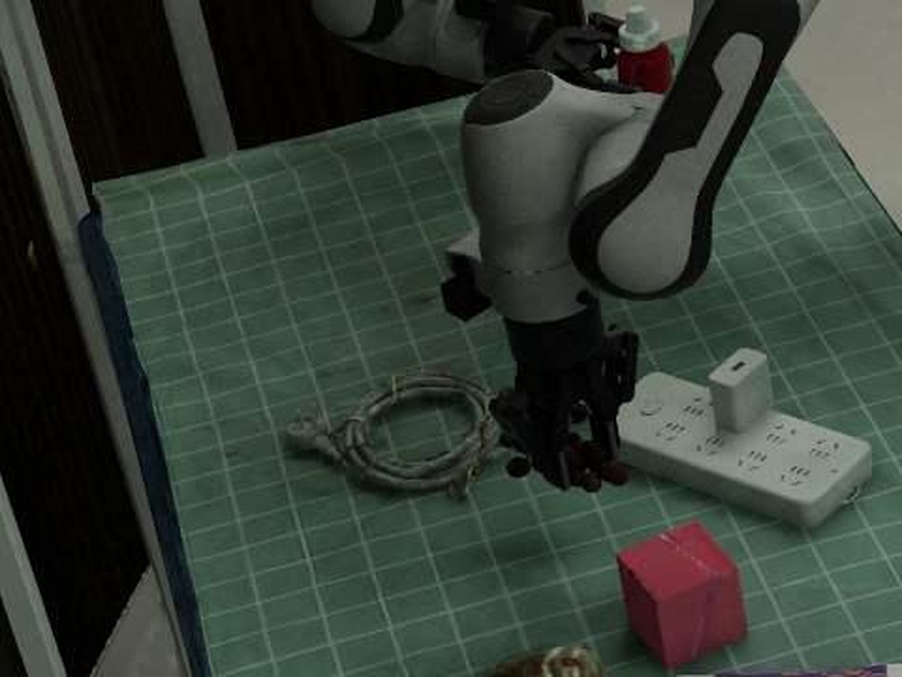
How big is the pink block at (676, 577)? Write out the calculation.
Real size ≈ 9.7 cm
Edge pixels: (659, 536), (707, 652)
Apparent size = √((707 − 659)² + (652 − 536)²) = 126 px
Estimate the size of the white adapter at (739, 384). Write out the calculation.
Real size ≈ 6.4 cm
Edge pixels: (734, 351), (747, 428)
Apparent size = √((747 − 734)² + (428 − 351)²) = 78 px
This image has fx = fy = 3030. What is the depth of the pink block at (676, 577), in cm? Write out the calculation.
Depth = focal length × real size / apparent size = 3030 × 9.7 / 126 = 233.3 cm
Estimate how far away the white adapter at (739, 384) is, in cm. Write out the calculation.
Depth = focal length × real size / apparent size = 3030 × 6.4 / 78 = 248.6 cm
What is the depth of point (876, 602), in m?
2.338
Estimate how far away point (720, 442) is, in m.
2.499
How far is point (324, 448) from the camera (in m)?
2.642
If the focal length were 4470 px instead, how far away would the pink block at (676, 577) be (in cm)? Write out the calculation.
Depth = focal length × real size / apparent size = 4470 × 9.7 / 126 = 344.1 cm
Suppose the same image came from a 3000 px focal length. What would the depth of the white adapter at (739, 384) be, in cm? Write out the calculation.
Depth = focal length × real size / apparent size = 3000 × 6.4 / 78 = 246.2 cm
